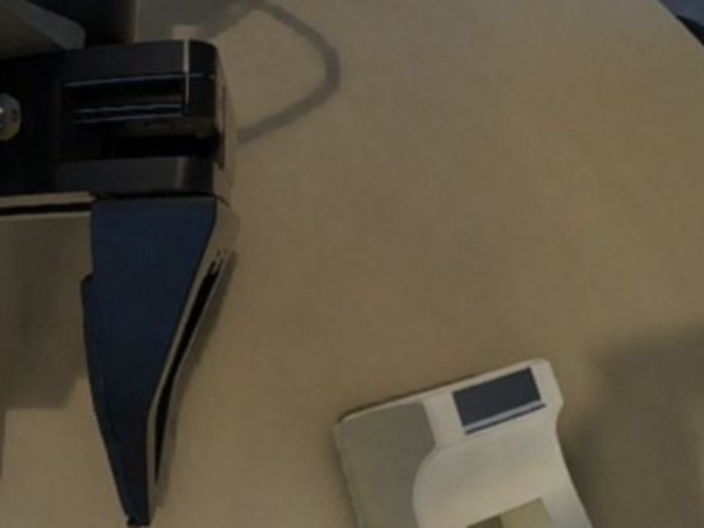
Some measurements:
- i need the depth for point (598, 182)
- 21.9 centimeters.
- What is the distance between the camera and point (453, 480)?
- 11.9 centimeters.
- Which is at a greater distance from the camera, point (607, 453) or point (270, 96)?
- Point (270, 96).
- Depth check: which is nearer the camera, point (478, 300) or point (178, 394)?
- Point (178, 394).
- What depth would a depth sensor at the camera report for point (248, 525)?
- 14.1 centimeters.
